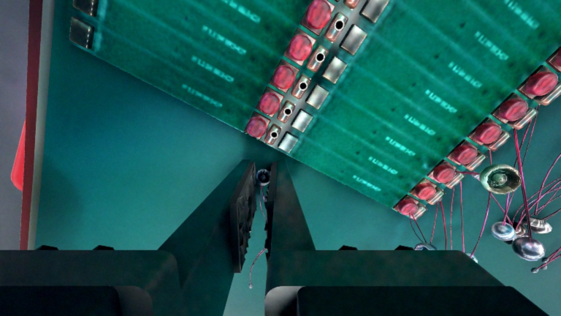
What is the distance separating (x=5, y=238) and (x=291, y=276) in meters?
1.971

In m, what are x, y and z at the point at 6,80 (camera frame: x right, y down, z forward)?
(-1.029, -0.290, 0.833)

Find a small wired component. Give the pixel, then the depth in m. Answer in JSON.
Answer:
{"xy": [259, 177], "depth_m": 0.101}

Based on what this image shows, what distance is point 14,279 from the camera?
0.081 feet

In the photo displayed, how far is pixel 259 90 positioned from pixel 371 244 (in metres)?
0.108

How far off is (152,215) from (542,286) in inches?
9.90

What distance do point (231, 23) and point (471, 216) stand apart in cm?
14.9

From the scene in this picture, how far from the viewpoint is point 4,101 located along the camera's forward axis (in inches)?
34.21

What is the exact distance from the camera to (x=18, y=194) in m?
1.080

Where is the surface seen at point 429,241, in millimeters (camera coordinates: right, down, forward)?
(86, 49, 129)

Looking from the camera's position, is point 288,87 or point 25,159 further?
point 25,159

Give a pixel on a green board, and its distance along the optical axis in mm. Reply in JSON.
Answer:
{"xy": [405, 129], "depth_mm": 92}

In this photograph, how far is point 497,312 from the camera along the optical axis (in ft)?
0.068

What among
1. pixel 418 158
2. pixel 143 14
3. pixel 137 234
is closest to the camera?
pixel 143 14

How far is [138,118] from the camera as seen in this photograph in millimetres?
95

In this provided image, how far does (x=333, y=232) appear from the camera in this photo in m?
0.125

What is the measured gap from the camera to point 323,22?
0.234 ft

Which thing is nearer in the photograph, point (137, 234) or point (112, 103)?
point (112, 103)

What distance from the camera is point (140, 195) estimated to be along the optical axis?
113 mm
